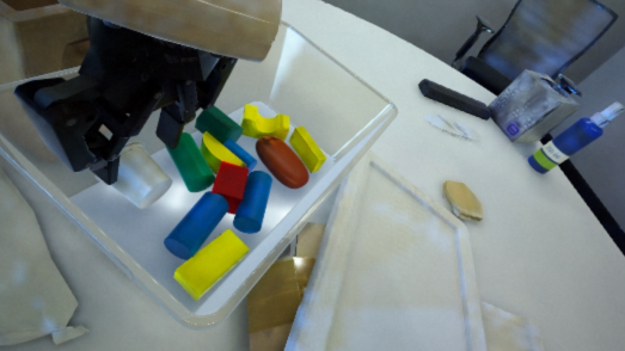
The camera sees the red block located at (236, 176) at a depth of 335 millimetres.
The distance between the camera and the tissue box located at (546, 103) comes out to 700 millimetres.
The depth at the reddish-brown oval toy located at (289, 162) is 392 millimetres.
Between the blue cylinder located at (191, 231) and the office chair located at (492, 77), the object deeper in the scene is the office chair.
